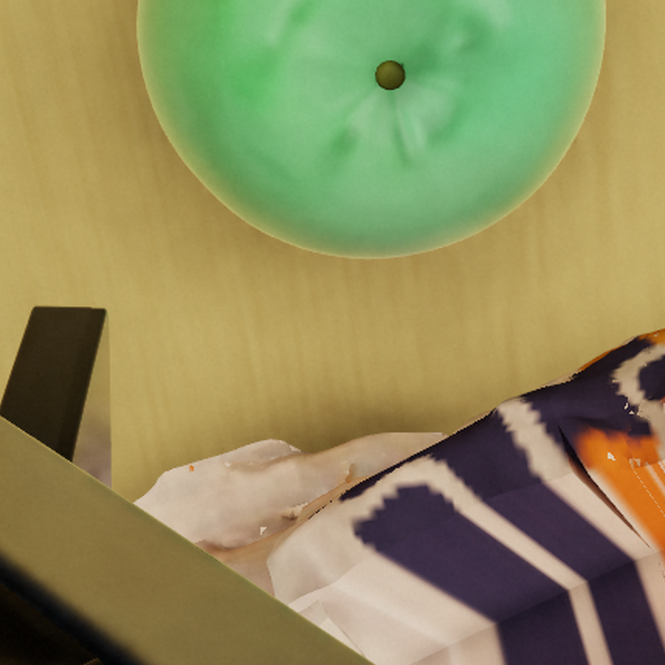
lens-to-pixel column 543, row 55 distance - 0.26 m
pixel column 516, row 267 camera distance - 0.35 m
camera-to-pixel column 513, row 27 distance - 0.26 m
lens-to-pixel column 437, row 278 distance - 0.35 m
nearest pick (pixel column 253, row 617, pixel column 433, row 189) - Pixel column 253, row 617
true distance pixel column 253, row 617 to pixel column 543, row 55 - 0.18 m
